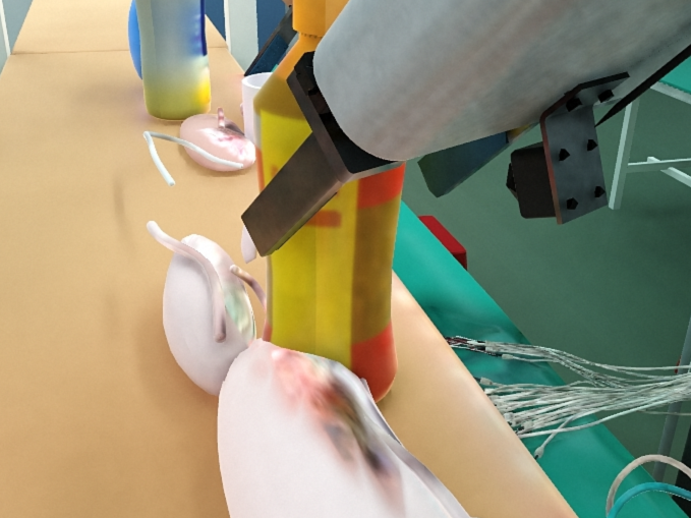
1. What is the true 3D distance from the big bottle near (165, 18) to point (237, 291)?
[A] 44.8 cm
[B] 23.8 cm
A
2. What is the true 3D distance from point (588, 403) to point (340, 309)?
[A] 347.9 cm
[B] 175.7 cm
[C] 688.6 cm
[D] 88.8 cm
D
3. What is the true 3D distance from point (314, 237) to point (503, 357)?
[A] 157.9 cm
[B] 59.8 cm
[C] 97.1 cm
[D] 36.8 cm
C
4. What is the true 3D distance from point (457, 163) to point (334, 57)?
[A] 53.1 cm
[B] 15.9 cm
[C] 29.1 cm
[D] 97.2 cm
B
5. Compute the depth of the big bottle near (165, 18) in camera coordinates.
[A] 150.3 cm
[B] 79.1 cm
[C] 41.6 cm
B
